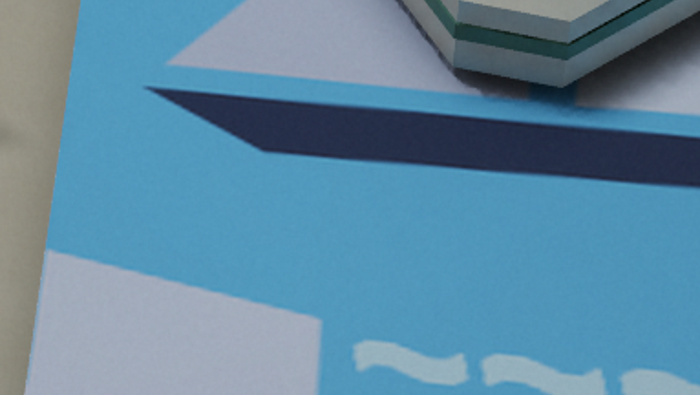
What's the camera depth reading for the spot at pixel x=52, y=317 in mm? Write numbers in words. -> six hundred forty-eight millimetres
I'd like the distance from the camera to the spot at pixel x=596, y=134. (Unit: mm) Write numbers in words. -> six hundred sixty-three millimetres
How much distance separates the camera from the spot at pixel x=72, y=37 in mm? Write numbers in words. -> six hundred ninety-eight millimetres
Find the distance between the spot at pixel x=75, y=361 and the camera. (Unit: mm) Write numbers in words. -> six hundred forty-five millimetres
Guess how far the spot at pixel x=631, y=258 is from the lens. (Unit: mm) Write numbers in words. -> six hundred fifty-five millimetres
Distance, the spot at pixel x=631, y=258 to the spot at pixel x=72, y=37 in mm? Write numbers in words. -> eighty-nine millimetres
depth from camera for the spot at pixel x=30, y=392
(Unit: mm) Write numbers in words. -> six hundred forty-three millimetres
